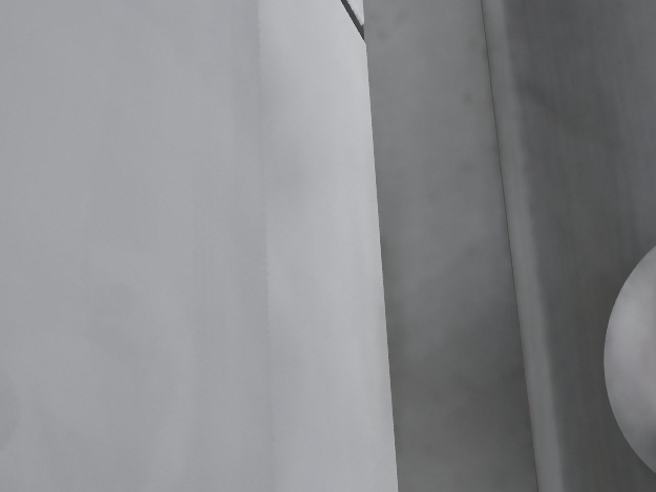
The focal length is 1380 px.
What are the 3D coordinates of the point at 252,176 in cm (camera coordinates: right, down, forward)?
(-1.3, -1.2, 23.6)

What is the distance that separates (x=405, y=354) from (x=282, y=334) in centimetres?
8.1

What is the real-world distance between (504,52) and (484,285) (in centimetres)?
5.8

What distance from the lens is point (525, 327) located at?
1.005ft

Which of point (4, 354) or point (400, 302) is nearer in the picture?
point (4, 354)

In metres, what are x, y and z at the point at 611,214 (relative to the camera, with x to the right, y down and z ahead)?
(0.063, -0.007, 0.306)

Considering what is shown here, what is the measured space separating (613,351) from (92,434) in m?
0.138

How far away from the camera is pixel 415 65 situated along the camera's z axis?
0.340 metres

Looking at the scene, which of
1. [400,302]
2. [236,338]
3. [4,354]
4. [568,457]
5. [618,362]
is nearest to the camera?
[4,354]

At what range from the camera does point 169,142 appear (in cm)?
20.1

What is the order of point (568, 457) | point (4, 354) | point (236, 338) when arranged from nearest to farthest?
point (4, 354), point (236, 338), point (568, 457)

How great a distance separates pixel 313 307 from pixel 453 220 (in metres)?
0.073

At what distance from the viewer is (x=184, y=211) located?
0.202 metres

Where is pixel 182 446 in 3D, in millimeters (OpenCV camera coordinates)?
(-20, 27, 187)

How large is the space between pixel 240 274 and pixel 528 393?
102mm

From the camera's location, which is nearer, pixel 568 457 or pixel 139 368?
pixel 139 368

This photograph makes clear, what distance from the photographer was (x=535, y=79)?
0.323 metres

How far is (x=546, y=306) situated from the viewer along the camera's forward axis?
0.994ft

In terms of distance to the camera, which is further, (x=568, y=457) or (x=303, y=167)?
(x=568, y=457)

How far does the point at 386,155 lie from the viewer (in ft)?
1.095

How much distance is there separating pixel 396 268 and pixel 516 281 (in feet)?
0.095

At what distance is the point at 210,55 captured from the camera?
0.225 metres

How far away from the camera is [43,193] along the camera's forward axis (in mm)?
159
